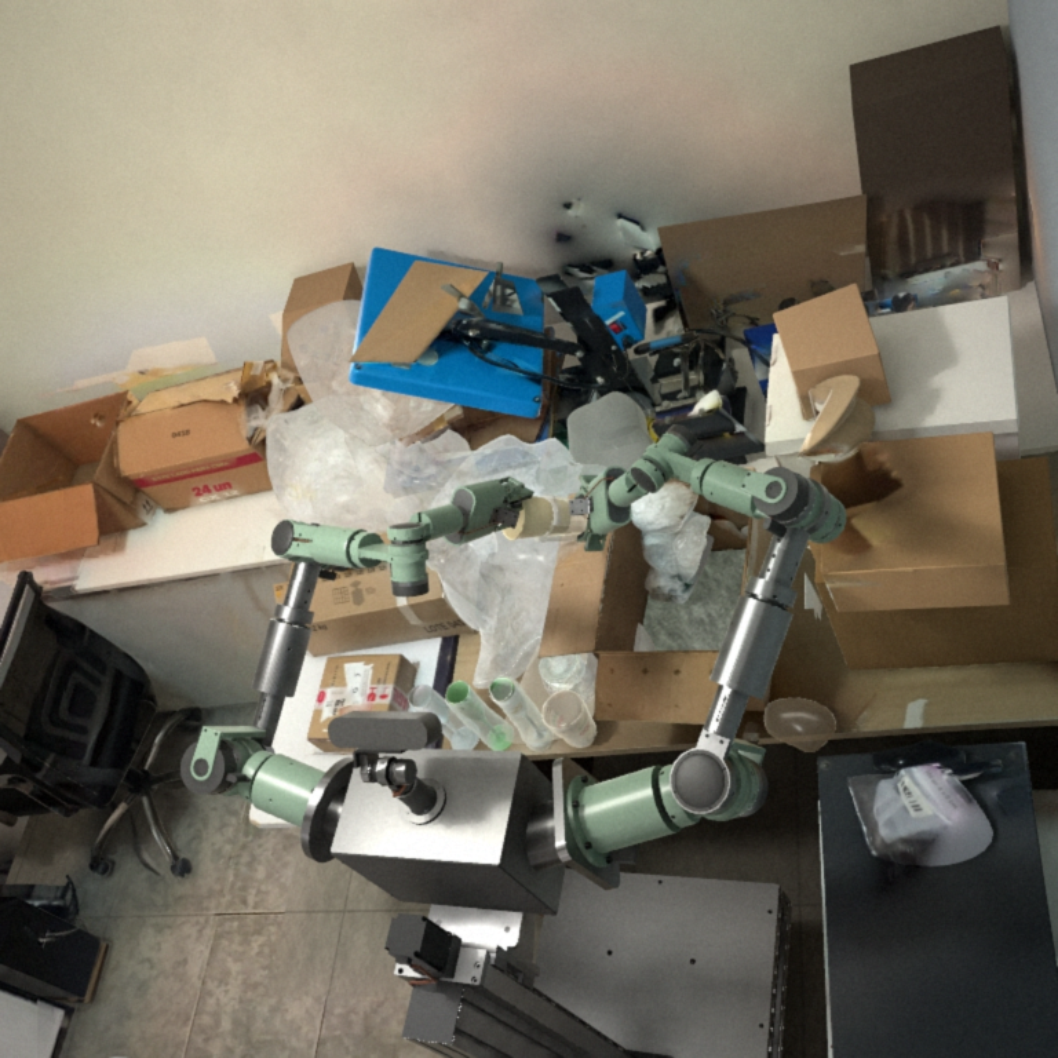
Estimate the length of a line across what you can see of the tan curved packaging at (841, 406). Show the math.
Real span ≈ 14.1 cm
Opposite edges: (832, 460), (848, 374)
Span in the image = √((848 − 832)² + (460 − 374)²) = 87 px
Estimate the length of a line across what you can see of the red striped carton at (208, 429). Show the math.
Real span ≈ 34.8 cm
Opposite edges: (197, 378), (224, 501)
Span in the image = √((224 − 197)² + (501 − 378)²) = 126 px
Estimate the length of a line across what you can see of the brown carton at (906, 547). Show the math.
Real span ≈ 27.7 cm
Opposite edges: (897, 439), (912, 608)
Span in the image = √((912 − 897)² + (608 − 439)²) = 170 px
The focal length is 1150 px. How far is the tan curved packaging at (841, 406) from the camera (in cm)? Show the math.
Depth = focal length × real span ÷ span in the image = 1150 × 14.1 ÷ 87 = 186.4 cm
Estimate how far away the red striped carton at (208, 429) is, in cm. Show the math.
Depth = focal length × real span ÷ span in the image = 1150 × 34.8 ÷ 126 = 317.6 cm
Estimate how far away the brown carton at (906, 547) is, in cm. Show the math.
Depth = focal length × real span ÷ span in the image = 1150 × 27.7 ÷ 170 = 187.4 cm
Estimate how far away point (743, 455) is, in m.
2.45
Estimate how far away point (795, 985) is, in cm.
267.1
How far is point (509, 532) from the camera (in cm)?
202.5
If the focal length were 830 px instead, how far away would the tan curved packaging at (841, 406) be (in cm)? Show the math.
Depth = focal length × real span ÷ span in the image = 830 × 14.1 ÷ 87 = 134.5 cm
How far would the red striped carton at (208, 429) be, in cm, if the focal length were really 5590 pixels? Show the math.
Depth = focal length × real span ÷ span in the image = 5590 × 34.8 ÷ 126 = 1543.9 cm
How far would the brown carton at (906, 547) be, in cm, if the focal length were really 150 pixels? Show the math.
Depth = focal length × real span ÷ span in the image = 150 × 27.7 ÷ 170 = 24.4 cm
